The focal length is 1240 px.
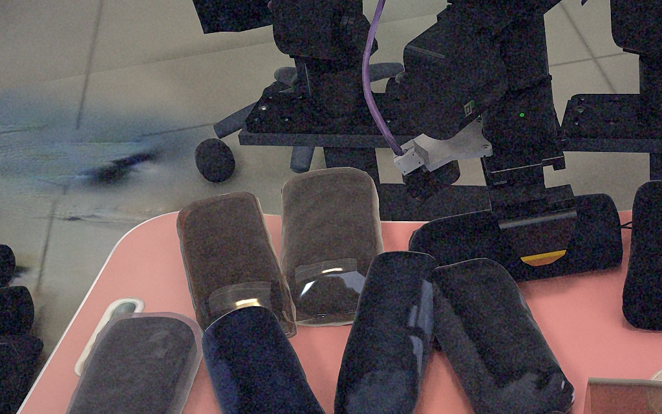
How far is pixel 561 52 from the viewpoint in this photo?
1933 millimetres

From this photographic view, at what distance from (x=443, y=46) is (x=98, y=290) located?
1.390 feet

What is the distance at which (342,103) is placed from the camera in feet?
4.09

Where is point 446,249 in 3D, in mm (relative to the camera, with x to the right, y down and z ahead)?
(93, 34, 1003)

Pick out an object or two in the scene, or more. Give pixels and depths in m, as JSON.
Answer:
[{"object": "sleeved dark brown pouch", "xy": [319, 268], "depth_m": 0.994}]

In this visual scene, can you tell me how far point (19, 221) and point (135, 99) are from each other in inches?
13.99

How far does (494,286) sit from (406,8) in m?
1.28

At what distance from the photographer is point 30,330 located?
4.850ft

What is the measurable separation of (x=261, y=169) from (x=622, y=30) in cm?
75.7

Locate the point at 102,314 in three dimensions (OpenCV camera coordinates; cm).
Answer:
(-19.9, 9.4, 108.3)

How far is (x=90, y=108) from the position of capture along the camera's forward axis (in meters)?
2.02

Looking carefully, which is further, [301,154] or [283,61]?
[283,61]

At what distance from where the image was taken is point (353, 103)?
1250mm

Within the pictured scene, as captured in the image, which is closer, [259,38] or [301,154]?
[301,154]

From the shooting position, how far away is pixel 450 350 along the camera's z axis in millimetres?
920

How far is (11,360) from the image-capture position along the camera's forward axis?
4.361 ft

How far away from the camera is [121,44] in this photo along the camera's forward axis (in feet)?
7.26

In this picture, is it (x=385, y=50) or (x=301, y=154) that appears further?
(x=385, y=50)
